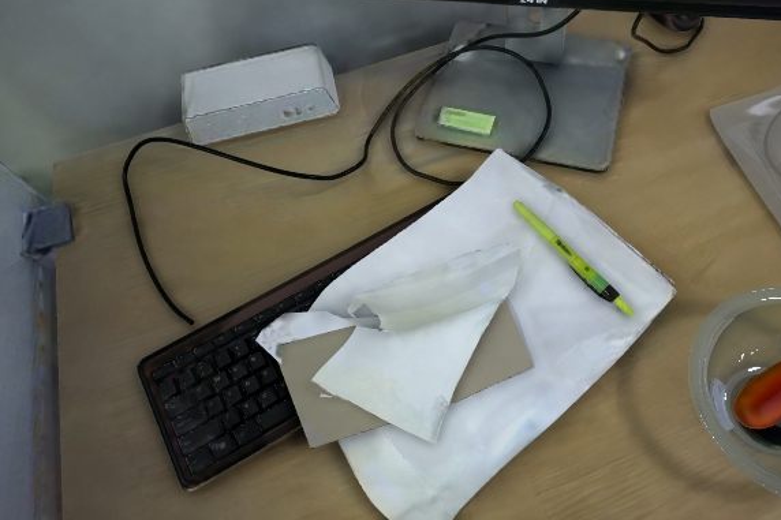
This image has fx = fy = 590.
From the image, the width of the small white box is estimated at 9.3 cm.
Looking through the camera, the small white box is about 69.9 cm away.
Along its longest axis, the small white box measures 18.4 cm.
